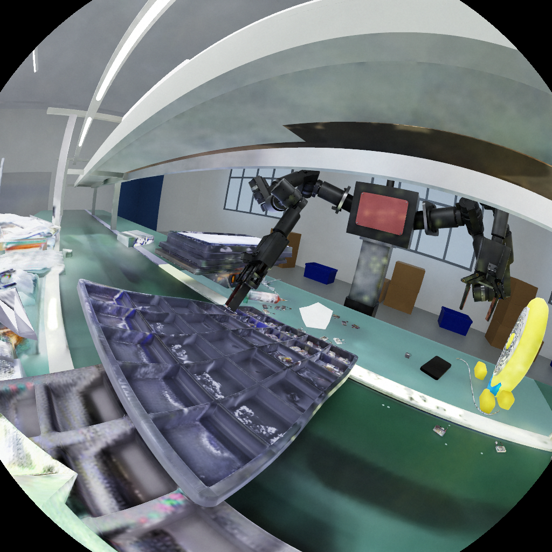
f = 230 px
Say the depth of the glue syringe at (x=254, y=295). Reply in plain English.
It's roughly 87.8 cm from the lens.
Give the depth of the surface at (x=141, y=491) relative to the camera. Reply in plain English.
Roughly 11.1 cm.
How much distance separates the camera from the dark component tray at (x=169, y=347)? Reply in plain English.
30.4 cm, roughly.
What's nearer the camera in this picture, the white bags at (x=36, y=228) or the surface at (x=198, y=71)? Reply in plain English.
The surface at (x=198, y=71).
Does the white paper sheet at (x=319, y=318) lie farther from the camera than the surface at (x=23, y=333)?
Yes.
